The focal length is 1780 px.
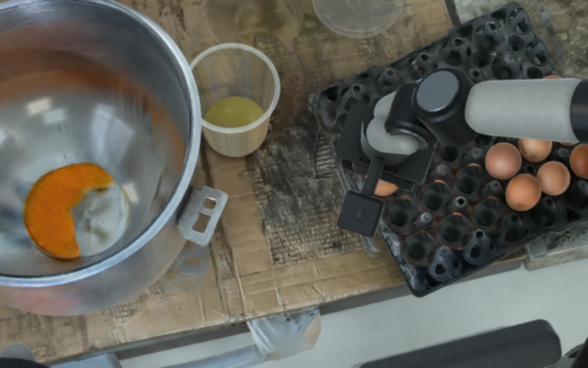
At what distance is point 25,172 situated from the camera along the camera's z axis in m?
2.090

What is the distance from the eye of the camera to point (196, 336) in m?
2.067

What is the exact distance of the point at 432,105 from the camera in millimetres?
1761

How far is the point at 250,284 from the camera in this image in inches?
81.15

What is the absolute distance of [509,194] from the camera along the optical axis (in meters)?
2.018

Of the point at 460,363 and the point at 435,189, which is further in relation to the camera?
the point at 435,189

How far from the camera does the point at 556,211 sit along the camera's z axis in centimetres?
204.3

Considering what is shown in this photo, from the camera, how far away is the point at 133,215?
81.95 inches

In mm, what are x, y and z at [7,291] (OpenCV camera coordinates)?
(-298, 112, 1851)

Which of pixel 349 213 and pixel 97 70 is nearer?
pixel 349 213

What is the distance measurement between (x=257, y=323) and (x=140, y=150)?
243 millimetres

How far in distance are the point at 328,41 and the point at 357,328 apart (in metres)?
0.360

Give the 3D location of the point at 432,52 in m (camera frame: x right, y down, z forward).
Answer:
(0.165, -0.157, 2.131)

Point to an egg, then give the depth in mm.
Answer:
(523,198), 2007 mm

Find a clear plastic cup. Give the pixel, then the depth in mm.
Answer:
(231, 113), 2127 mm

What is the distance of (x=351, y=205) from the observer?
6.230ft

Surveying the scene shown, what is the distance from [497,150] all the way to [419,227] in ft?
0.407

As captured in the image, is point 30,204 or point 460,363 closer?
point 460,363

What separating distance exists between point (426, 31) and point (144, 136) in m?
0.373
